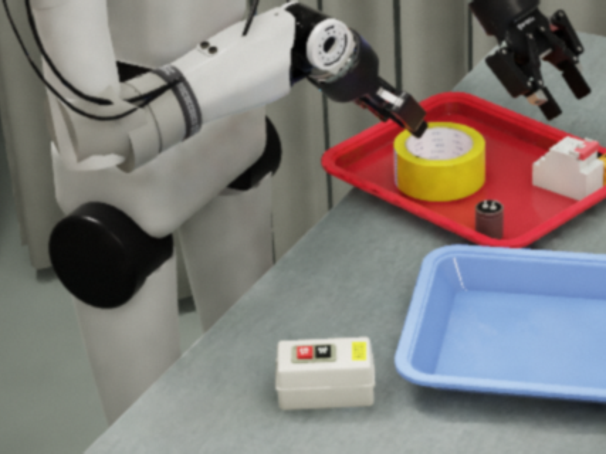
farther from camera (the off-white switch box at (325, 383) vs the yellow tape at (426, 175)): the yellow tape
farther from camera (the surface at (538, 267) vs the surface at (266, 207)): the surface at (266, 207)
distance from camera to the white circuit breaker at (565, 170): 2.07 m
real distance the blue tray at (582, 315) to the white circuit breaker at (565, 170): 0.25 m
viewer distance to the blue tray at (582, 315): 1.88 m
